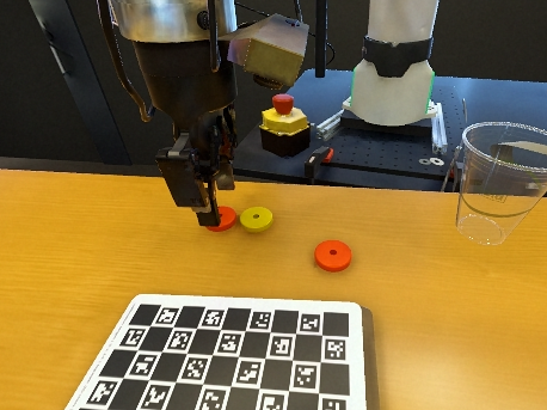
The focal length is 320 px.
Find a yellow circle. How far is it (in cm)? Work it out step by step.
Pixel: (263, 215)
Endpoints: (240, 219), (272, 219)
Span in the image = 272 − 240 = 32 px
Physical span ≈ 3.6 cm
Depth = focal length × physical span ÷ span in the image = 320 × 3.6 ÷ 32 = 36.0 cm
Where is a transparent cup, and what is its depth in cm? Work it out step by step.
Pixel: (532, 154)
Endpoints: (515, 228), (522, 124)
Span in the image = √((522 − 515)² + (228 − 124)²) = 104 px
Physical span ≈ 10.6 cm
Depth = focal length × physical span ÷ span in the image = 320 × 10.6 ÷ 104 = 32.6 cm
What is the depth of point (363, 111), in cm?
60.8
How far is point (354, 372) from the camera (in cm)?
21.6
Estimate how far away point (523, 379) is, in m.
0.23
